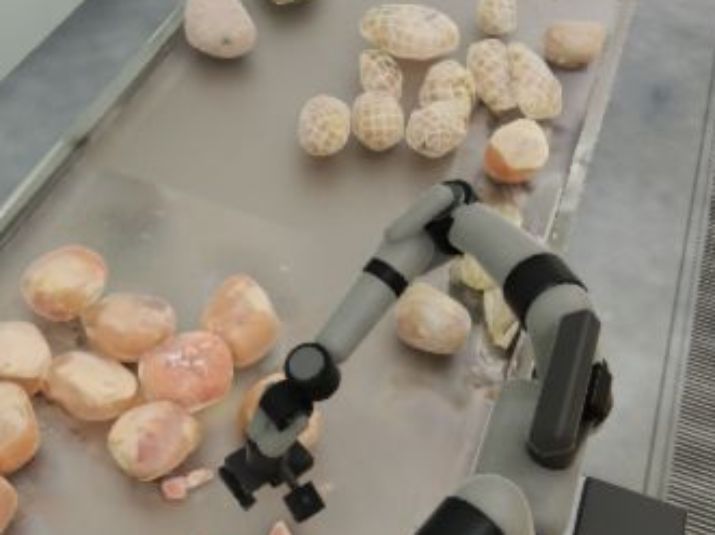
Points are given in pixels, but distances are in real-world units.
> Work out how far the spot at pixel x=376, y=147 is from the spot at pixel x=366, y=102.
0.3 ft
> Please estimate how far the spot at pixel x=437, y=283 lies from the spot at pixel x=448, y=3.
3.3 ft
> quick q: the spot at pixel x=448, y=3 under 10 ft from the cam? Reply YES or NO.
YES
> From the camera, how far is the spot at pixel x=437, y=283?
6.4 ft
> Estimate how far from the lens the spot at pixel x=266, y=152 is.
7.1 ft
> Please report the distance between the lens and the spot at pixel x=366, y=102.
7.1 ft
